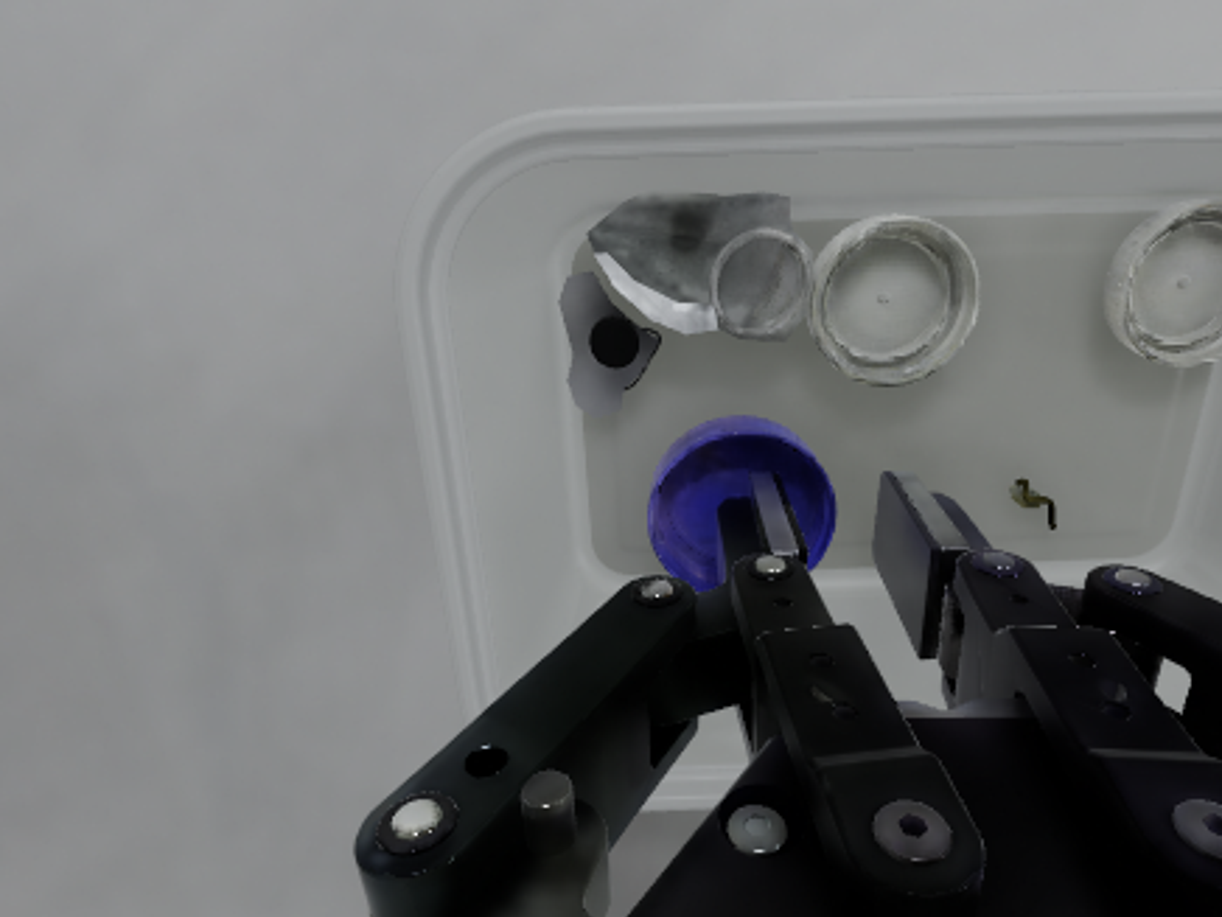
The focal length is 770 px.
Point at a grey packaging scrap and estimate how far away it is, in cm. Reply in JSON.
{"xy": [749, 265], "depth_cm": 14.1}
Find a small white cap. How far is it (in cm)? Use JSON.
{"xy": [878, 335], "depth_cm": 15.8}
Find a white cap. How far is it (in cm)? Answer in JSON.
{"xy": [1220, 281], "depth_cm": 15.6}
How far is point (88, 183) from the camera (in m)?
0.147
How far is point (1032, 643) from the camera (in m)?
0.093
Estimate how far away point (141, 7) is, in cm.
13.6
